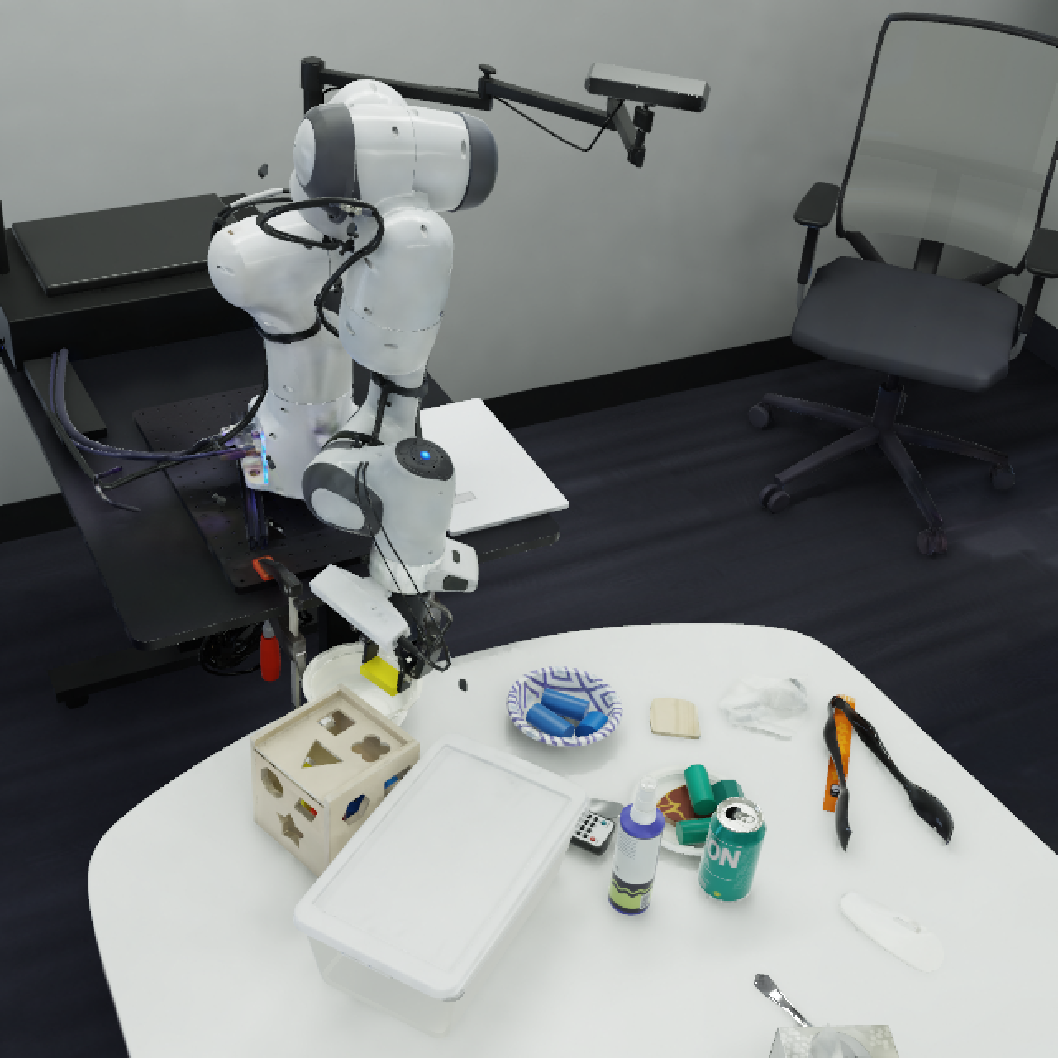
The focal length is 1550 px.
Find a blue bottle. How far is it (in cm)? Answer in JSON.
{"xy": [635, 886], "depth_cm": 176.5}
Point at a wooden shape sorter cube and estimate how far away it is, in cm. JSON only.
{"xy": [352, 754], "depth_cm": 178.9}
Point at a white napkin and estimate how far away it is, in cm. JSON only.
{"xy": [749, 695], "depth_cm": 208.9}
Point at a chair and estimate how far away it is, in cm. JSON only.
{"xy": [847, 314], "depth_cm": 357.6}
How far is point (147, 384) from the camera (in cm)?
238.0
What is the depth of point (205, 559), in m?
2.043
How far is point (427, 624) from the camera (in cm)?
207.2
